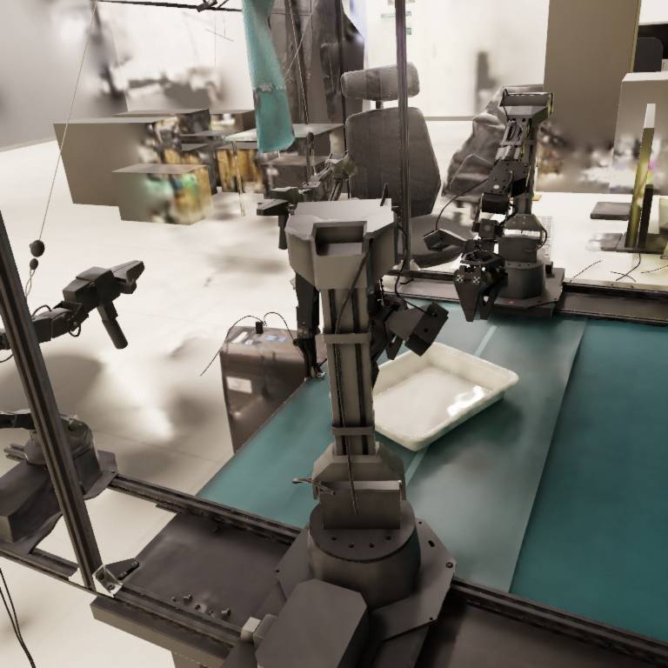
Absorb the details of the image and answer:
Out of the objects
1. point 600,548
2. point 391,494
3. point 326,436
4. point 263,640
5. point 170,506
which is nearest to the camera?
point 263,640

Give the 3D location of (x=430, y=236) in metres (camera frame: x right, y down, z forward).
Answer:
(0.180, -0.182, 1.178)

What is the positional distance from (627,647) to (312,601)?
34.2 cm

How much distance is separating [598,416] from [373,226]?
0.737 m

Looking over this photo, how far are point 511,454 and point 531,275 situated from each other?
56.3 centimetres

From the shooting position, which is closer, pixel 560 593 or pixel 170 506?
pixel 560 593

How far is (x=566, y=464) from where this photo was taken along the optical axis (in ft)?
3.210

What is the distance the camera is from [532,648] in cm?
70.2

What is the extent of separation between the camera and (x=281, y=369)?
1932 mm

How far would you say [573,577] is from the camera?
78.2cm

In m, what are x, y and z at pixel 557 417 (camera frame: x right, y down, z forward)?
(0.387, 0.145, 1.094)

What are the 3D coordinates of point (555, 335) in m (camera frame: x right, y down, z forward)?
(0.479, 0.003, 1.371)

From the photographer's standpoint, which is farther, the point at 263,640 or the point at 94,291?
the point at 94,291

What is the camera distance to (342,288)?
55.3 centimetres

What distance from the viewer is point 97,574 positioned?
0.785 meters

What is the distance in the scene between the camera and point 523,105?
4.260 ft

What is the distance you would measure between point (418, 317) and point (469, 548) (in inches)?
12.47

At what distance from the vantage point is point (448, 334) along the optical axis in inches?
55.53

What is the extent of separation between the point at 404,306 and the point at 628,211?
5.074 ft

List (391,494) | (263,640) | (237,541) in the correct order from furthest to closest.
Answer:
(237,541)
(391,494)
(263,640)

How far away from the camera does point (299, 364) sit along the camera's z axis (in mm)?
1902

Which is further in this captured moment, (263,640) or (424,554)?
(424,554)

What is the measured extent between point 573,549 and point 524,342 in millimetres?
597
